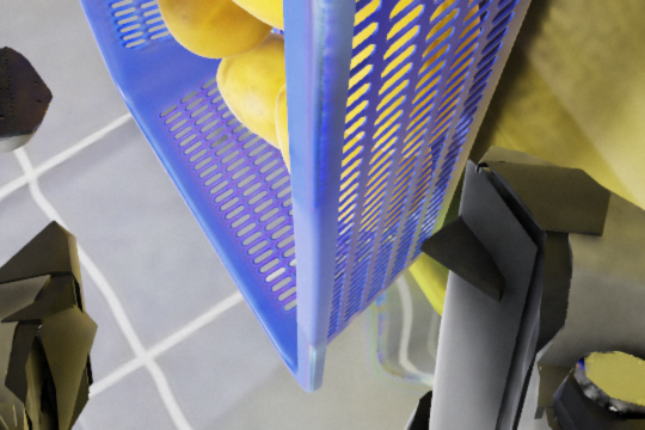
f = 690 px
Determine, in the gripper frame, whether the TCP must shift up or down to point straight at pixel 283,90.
Go down.
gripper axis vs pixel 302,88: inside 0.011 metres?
no
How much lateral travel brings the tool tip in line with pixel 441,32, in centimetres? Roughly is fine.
5 centimetres to the right, roughly.
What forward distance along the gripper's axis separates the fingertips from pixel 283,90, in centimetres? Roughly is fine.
I'd say 22 centimetres.
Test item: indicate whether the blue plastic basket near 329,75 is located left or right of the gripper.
Confirmed: right.
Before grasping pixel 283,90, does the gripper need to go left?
no
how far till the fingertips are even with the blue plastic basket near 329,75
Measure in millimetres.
Looks like 23 millimetres.
